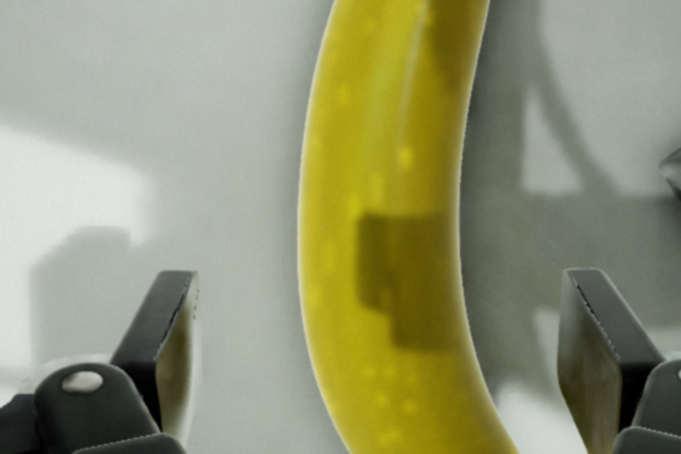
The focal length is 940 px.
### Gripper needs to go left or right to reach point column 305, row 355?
Left.

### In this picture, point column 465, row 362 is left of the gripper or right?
Right.

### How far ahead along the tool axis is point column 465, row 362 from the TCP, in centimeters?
4.2 cm.

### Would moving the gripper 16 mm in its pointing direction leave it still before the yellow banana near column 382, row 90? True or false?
True.

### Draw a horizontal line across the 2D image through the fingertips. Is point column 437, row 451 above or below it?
Below.

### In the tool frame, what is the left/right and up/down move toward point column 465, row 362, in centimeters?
Right 2.2 cm and down 3.3 cm.

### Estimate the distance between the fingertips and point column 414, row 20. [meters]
0.061 m.

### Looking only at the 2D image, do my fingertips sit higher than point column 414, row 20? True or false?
False.

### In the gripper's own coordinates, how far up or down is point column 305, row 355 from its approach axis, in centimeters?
Down 4.6 cm.

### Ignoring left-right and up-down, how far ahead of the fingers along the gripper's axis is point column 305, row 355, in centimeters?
7.0 cm.

